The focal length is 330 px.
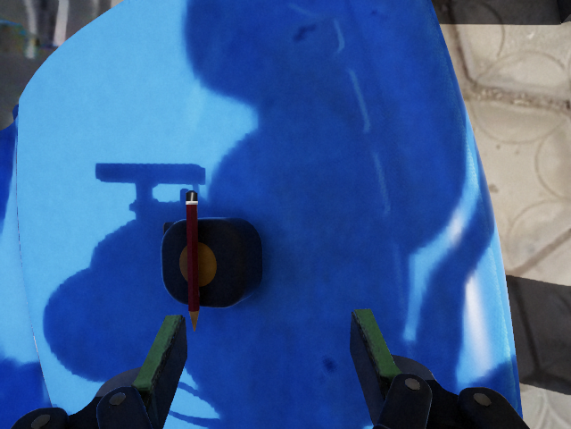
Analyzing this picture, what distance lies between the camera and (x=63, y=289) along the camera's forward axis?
301 millimetres

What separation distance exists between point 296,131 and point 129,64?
145 millimetres

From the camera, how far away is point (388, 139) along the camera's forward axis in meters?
0.203

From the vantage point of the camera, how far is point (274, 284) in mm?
236

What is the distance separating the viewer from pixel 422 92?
19.8cm

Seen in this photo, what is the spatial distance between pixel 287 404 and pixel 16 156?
1.050ft

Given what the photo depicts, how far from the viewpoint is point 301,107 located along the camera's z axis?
0.726 feet

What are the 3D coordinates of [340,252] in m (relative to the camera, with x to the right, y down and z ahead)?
(0.036, 0.025, 0.217)

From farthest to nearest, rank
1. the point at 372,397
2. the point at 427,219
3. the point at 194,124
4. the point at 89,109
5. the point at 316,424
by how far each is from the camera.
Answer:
the point at 89,109
the point at 194,124
the point at 316,424
the point at 427,219
the point at 372,397

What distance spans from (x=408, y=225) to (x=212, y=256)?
0.124 m

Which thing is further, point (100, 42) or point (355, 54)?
point (100, 42)

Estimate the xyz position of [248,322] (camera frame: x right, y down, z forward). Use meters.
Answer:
(-0.027, 0.079, 0.243)

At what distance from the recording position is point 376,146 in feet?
0.676

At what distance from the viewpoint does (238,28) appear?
228 mm

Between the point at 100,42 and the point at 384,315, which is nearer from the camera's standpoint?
the point at 384,315

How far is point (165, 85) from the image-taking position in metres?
0.251

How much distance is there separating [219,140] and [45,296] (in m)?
0.225

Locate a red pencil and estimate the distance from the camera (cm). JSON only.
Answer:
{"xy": [190, 197], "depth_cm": 21.0}
